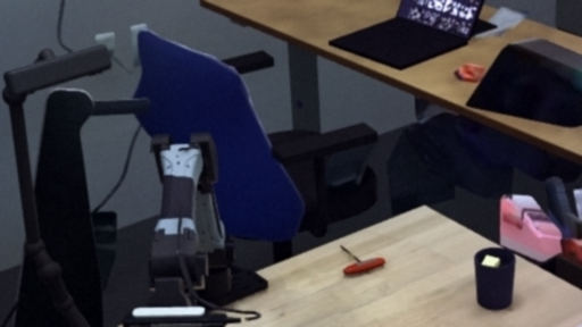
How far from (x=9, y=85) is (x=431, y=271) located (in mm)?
900

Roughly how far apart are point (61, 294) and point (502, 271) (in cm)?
76.6

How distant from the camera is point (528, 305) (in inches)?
105.31

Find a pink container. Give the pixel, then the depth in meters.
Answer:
(528,229), 3.078 meters

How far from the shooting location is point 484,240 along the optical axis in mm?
2895

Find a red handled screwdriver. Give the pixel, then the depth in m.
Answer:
[365,265], 2.803 m

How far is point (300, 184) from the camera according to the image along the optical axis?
3.959m

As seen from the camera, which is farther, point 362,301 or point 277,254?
point 277,254

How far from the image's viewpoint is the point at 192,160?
2.362 metres

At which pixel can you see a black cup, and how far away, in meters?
(492,283), 2.637 meters

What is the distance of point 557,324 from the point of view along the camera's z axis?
261.7 cm

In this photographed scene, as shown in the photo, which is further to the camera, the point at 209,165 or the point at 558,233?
the point at 558,233

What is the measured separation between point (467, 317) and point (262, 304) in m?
0.372

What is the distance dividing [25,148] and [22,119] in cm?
5.2

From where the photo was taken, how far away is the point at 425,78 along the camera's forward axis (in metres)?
3.800

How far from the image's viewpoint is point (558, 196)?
3.105 metres

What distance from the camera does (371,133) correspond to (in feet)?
12.187

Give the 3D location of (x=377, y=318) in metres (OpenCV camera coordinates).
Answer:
(0.154, 0.275, 2.666)

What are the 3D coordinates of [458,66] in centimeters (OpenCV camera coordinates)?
(43.0, -24.9, 386.0)

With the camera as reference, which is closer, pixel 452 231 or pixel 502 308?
pixel 502 308
